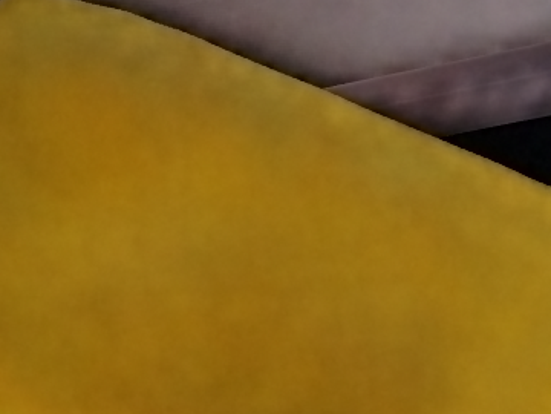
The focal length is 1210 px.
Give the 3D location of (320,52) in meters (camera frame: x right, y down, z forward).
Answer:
(0.005, -0.018, 0.147)

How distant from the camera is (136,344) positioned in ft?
0.474

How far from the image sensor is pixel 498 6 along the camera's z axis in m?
0.146

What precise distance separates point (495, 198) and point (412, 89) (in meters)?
0.016

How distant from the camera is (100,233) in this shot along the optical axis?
0.142 meters

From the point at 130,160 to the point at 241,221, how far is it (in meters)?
0.015

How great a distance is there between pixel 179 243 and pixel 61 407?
0.083 feet

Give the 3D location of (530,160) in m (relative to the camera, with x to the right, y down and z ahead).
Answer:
(0.031, -0.006, 0.146)

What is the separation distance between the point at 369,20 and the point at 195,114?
0.024m

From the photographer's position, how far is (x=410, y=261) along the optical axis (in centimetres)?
14.4

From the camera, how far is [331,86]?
0.486 ft

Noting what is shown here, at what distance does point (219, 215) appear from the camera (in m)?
0.142

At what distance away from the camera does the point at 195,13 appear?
0.479 feet

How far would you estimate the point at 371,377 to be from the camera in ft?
0.480

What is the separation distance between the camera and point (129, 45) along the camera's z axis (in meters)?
0.139

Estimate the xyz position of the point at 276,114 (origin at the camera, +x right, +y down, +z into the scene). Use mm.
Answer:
(0, -11, 141)
